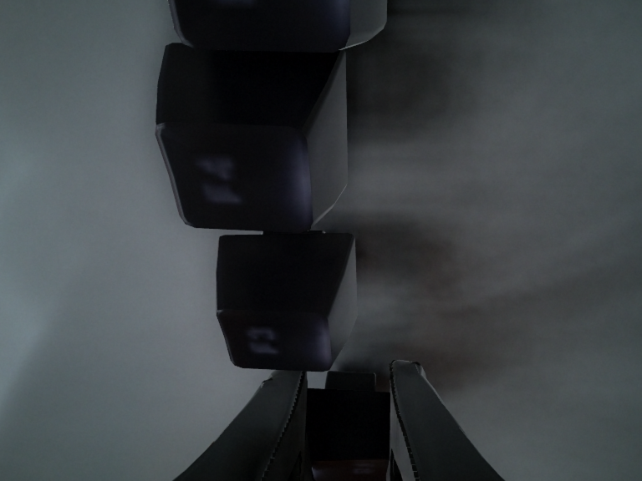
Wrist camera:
Depth check: which is nearer the camera, the spot at (263, 265) or the spot at (338, 356)? spot at (263, 265)
Depth check: which is nearer the camera, the spot at (277, 264) or the spot at (601, 380)? spot at (277, 264)
Depth check: which is nearer the camera, the spot at (605, 250) or the spot at (229, 402)? spot at (605, 250)
What's the distance from my viewpoint to the spot at (219, 346), in cm? Digits only. 9.6
